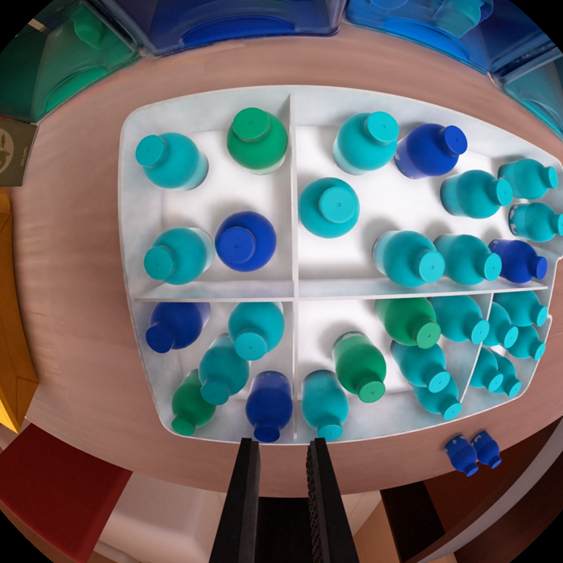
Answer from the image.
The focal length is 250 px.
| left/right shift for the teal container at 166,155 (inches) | left: 1.7 |
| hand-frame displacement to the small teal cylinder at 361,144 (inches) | right: 1.1, up: 5.1, forward: 0.8 |
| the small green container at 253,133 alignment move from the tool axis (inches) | left: 0.4, up: 5.1 |
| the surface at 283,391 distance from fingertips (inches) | 1.4 |
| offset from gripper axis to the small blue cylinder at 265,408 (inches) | left: 0.3, up: 0.5 |
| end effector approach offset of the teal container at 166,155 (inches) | 0.7 |
